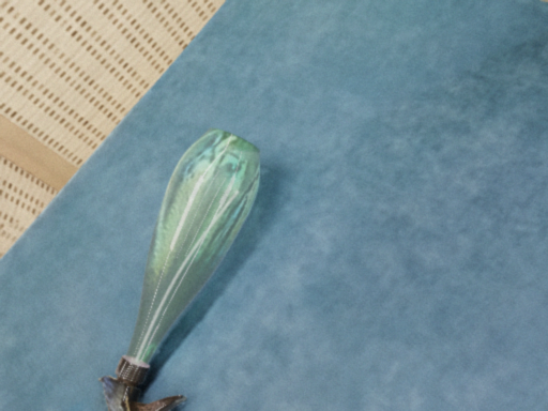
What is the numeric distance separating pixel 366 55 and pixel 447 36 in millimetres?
90

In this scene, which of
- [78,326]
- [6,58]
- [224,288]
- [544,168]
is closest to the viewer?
[544,168]

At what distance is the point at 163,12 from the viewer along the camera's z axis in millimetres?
1291

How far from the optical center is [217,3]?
1.356m

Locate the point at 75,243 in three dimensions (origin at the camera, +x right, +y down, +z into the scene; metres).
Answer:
(-0.246, 0.047, 0.765)

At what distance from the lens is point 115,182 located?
2.577ft

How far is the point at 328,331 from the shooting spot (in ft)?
1.838

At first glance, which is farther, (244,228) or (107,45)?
(107,45)

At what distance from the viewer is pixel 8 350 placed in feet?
2.398

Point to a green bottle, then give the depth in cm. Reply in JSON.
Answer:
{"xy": [200, 212], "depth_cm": 59.3}

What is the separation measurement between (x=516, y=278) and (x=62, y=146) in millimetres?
1060

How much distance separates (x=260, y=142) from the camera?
705 mm

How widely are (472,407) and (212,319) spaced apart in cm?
26.3

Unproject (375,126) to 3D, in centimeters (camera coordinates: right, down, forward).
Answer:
(10.5, -8.2, 64.4)

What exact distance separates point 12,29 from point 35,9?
0.187ft

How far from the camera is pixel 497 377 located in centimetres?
47.9

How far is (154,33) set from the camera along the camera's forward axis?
51.40 inches

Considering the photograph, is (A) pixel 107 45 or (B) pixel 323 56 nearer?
(B) pixel 323 56
